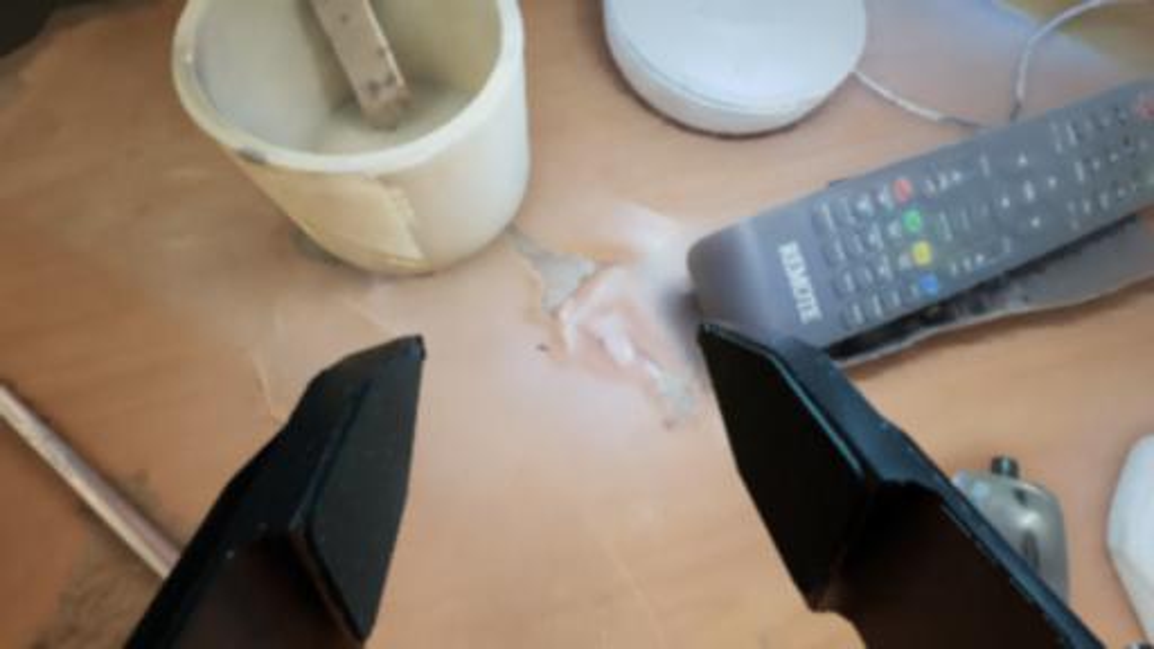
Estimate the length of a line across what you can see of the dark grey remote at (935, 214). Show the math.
Real size ≈ 5.0 cm
Edges: (912, 155), (964, 290)
Size in the image = √((964 - 912)² + (290 - 155)²) = 145 px
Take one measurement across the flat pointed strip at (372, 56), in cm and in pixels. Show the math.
Real size ≈ 1.9 cm
Edges: (345, 70), (389, 48)
Size in the image = √((389 - 345)² + (70 - 48)²) = 49 px
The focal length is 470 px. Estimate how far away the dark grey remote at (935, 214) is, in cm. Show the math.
Depth = focal length × real size / size in the image = 470 × 5.0 / 145 = 16.2 cm
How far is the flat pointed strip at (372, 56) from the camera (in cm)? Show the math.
Depth = focal length × real size / size in the image = 470 × 1.9 / 49 = 18.2 cm
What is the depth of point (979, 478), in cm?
16.6
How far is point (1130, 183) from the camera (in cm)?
18.5
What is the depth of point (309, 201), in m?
0.141
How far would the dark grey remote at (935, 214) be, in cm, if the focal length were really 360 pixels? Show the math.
Depth = focal length × real size / size in the image = 360 × 5.0 / 145 = 12.4 cm
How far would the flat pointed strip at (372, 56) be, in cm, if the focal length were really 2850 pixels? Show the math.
Depth = focal length × real size / size in the image = 2850 × 1.9 / 49 = 110.5 cm
